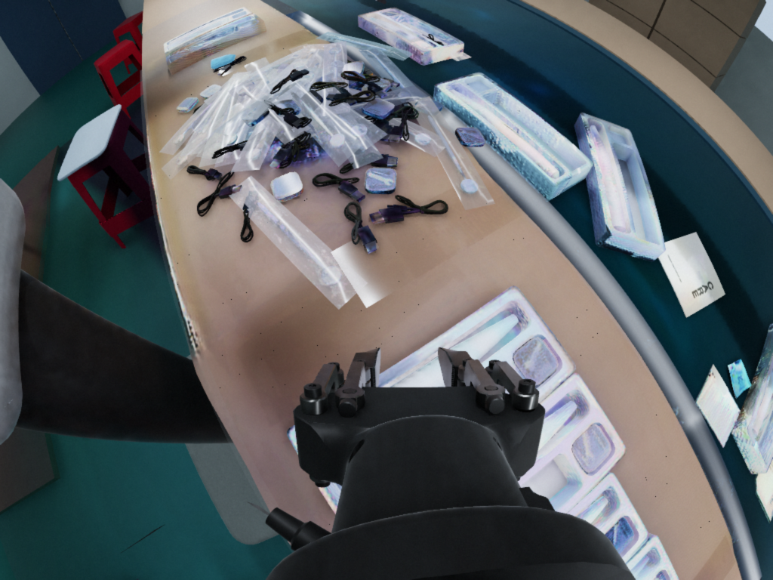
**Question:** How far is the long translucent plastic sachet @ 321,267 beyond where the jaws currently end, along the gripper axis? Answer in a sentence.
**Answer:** Looking down the gripper's axis, the fingertips are behind the long translucent plastic sachet @ 321,267 by 13.7 cm.

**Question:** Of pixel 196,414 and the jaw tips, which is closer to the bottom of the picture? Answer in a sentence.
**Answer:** Pixel 196,414 is nearer the bottom of the picture than the jaw tips.

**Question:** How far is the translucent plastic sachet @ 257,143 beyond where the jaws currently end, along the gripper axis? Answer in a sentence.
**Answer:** Looking down the gripper's axis, the fingertips are behind the translucent plastic sachet @ 257,143 by 19.7 cm.

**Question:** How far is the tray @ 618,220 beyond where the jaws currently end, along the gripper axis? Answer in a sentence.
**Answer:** Looking down the gripper's axis, the fingertips are behind the tray @ 618,220 by 16.4 cm.

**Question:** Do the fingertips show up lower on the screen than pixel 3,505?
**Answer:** No.

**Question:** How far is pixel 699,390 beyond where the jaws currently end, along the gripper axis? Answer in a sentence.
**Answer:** Looking down the gripper's axis, the fingertips are behind pixel 699,390 by 7.7 cm.

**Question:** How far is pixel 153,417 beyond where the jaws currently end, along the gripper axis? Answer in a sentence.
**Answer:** Looking down the gripper's axis, the fingertips are behind pixel 153,417 by 4.0 cm.

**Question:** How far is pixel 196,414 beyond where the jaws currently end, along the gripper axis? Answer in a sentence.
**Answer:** Looking down the gripper's axis, the fingertips are behind pixel 196,414 by 12.0 cm.

